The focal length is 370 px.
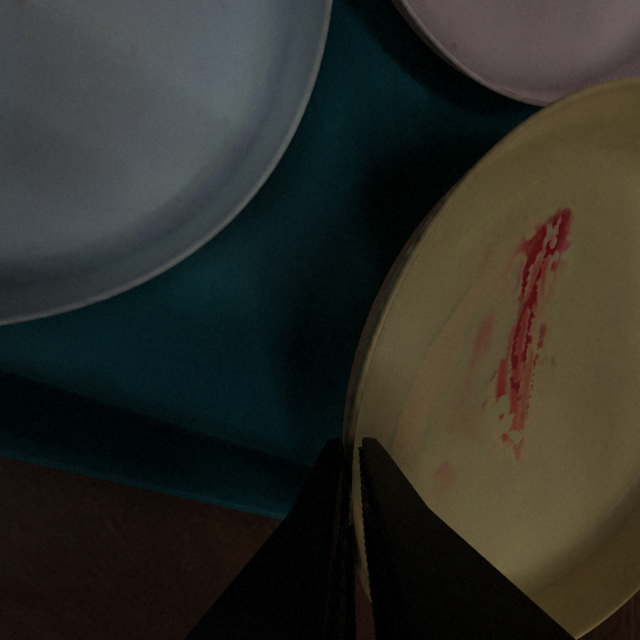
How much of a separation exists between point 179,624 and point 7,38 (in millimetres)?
212

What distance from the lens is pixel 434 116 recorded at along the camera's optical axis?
0.138 meters

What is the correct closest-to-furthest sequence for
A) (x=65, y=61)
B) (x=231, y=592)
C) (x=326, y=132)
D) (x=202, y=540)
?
1. (x=231, y=592)
2. (x=65, y=61)
3. (x=326, y=132)
4. (x=202, y=540)

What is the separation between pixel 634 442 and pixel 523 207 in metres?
0.124

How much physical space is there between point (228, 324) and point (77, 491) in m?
0.079

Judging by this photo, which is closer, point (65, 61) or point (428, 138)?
point (65, 61)

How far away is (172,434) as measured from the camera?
0.133 metres

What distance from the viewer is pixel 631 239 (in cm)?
12.5

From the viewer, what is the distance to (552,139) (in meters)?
0.102

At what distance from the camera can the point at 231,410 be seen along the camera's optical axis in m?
0.141

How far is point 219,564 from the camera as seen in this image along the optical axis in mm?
160

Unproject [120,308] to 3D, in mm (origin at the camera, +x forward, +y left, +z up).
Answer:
(120, 64, 4)

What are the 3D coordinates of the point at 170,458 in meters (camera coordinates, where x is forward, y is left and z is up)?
(0.127, 0.051, -0.047)

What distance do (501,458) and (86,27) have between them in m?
0.175

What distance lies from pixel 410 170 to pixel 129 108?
0.095 metres

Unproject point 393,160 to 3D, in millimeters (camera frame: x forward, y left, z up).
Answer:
(137, -28, 60)

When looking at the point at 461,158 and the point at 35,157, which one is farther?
the point at 461,158

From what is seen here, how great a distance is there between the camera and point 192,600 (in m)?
0.160

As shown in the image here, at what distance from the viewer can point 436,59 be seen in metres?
0.133

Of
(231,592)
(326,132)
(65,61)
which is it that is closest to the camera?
(231,592)

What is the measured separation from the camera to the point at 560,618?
0.135m

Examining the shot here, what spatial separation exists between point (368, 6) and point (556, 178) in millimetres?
84

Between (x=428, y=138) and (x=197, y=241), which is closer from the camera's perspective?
(x=197, y=241)
